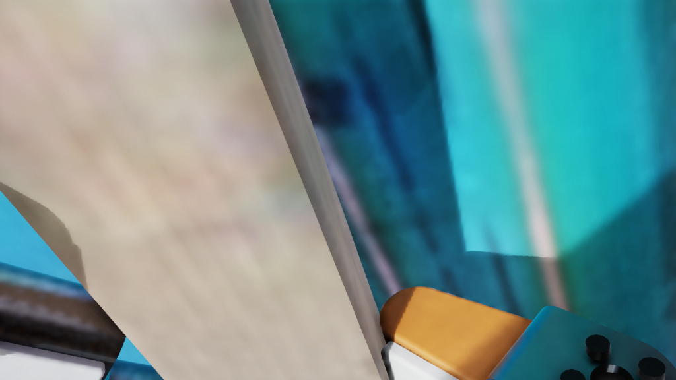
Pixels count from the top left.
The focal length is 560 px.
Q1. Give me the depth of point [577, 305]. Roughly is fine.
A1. The camera is 18 cm from point [577, 305].

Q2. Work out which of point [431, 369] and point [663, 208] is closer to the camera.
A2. Point [431, 369] is the nearer one.

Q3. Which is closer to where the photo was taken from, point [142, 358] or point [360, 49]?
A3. Pretty sure it's point [360, 49].

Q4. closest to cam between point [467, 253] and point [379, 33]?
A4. It looks like point [379, 33] is nearer.

